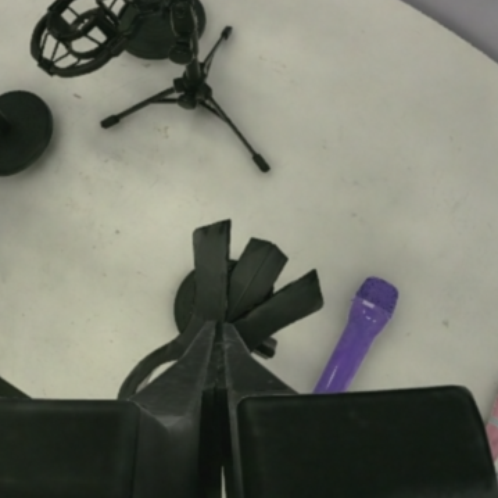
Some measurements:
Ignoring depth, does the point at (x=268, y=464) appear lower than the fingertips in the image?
yes
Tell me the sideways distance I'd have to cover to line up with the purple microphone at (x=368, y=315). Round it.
0.15 m right
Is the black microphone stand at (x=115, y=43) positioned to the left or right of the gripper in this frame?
left
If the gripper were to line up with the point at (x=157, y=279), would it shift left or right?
left
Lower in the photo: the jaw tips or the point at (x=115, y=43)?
the jaw tips
